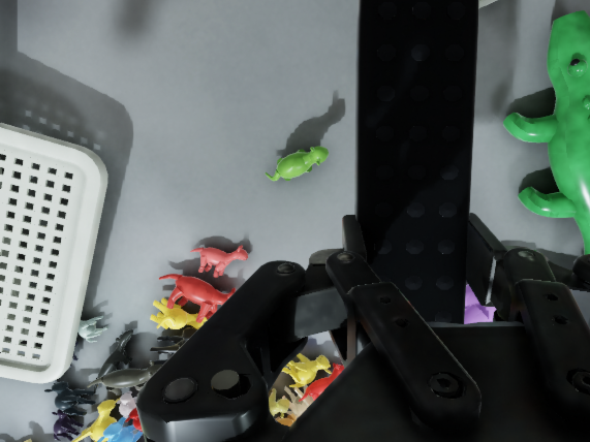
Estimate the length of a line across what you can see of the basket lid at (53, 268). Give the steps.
Physical size ~ 17.8 cm
Endpoints: (53, 137), (53, 381)
Apparent size = 381 - 137 = 244 px
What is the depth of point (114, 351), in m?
0.313
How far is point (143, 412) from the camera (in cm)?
7.3
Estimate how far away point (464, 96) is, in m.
0.147
